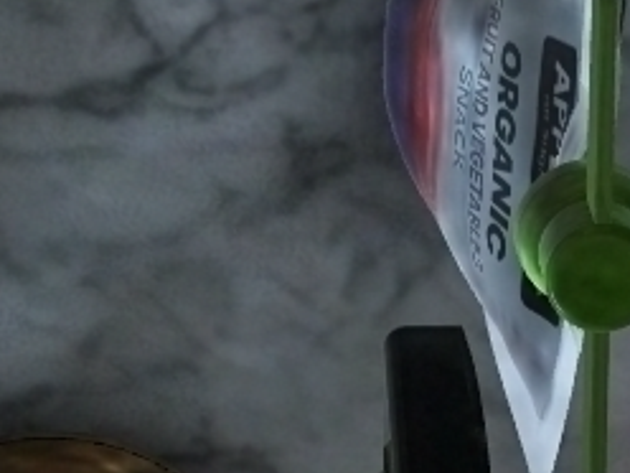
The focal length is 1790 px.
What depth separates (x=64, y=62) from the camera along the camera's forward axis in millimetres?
325

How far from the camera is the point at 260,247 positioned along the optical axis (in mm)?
337

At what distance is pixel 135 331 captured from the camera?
0.343 metres

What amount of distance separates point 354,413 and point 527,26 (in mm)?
124

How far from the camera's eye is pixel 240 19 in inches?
12.69

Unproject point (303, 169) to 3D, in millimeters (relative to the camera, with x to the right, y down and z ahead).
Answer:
(-2, -13, 332)

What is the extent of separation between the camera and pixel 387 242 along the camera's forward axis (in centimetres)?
33.7

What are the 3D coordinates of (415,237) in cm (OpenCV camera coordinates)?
(1.9, 0.0, 33.7)

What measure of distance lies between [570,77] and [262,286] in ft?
0.389

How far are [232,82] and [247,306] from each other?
44mm

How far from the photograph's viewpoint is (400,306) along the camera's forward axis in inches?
13.43

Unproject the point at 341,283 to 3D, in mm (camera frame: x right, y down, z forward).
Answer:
(5, 9, 340)

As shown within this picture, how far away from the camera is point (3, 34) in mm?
323

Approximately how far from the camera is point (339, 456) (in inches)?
13.85

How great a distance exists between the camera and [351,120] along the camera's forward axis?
0.329 meters
